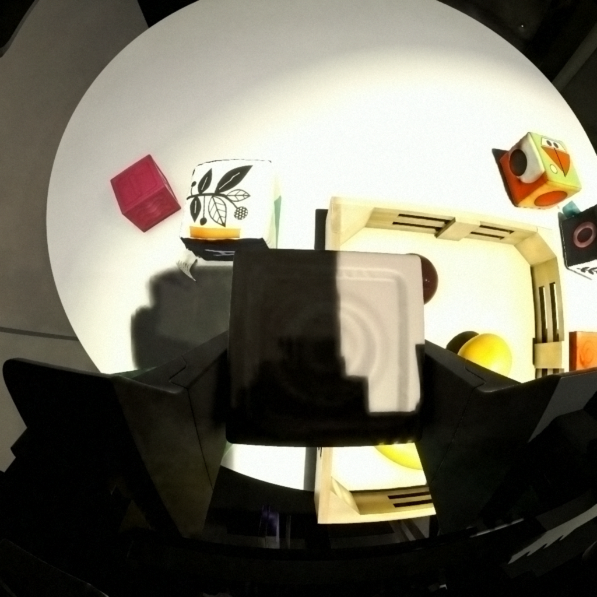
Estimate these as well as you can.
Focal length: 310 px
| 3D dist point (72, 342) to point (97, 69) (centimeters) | 81.9 |
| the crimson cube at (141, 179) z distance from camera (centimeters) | 27.3 |
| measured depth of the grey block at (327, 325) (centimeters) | 8.0 |
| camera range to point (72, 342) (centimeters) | 76.3 |
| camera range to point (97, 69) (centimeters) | 57.2 |
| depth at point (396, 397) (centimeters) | 7.6 |
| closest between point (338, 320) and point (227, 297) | point (338, 320) |
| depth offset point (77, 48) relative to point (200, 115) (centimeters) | 11.5 |
